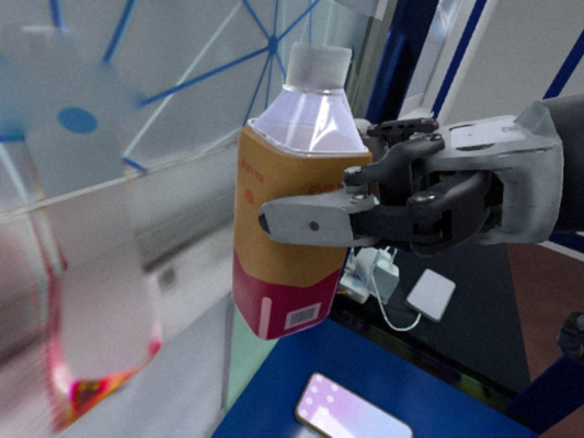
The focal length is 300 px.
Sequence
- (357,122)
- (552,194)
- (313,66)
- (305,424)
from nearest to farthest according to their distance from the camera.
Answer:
(552,194), (313,66), (357,122), (305,424)

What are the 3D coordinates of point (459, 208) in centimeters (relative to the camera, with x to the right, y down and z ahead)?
(5.8, -0.4, 10.2)

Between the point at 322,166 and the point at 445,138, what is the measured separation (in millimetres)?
59

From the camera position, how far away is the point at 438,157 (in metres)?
0.12

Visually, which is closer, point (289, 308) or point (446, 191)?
point (446, 191)

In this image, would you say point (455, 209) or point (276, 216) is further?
point (276, 216)

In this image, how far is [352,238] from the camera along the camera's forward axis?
0.12 metres

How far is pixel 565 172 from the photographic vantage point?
10.4cm

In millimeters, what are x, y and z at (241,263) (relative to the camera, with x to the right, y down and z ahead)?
(-33, 29, 192)

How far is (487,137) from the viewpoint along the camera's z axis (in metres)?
0.12

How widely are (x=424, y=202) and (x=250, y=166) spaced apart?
8.9 centimetres

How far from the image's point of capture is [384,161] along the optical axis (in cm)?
11.8

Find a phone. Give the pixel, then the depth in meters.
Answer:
(434, 303), 0.638 meters

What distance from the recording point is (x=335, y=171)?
148 mm

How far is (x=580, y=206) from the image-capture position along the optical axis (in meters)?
0.11

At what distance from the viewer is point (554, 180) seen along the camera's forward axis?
9.9 cm

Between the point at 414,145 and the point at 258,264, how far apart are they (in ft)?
0.34

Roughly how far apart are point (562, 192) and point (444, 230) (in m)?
0.04
